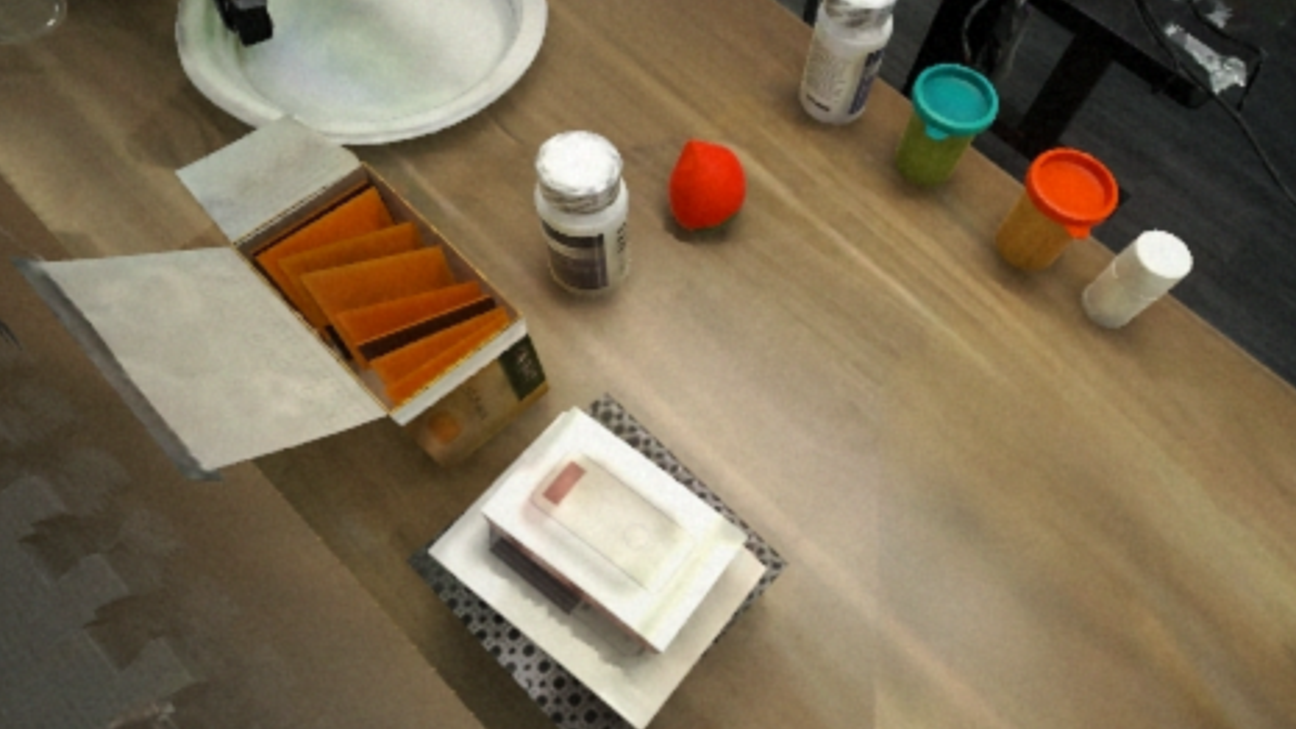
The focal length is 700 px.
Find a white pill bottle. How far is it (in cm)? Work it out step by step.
Pixel: (599, 240)
Edge pixels: (545, 241), (628, 235)
Apparent span = √((628 - 545)² + (241 - 235)²) = 83 px
True span ≈ 4.3 cm
Distance from the camera = focal length × true span / apparent span = 700 × 4.3 / 83 = 36.3 cm
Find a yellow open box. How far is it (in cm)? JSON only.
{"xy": [171, 326], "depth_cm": 25.9}
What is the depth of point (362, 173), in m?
0.326
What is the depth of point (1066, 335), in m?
0.425
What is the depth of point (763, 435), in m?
0.380
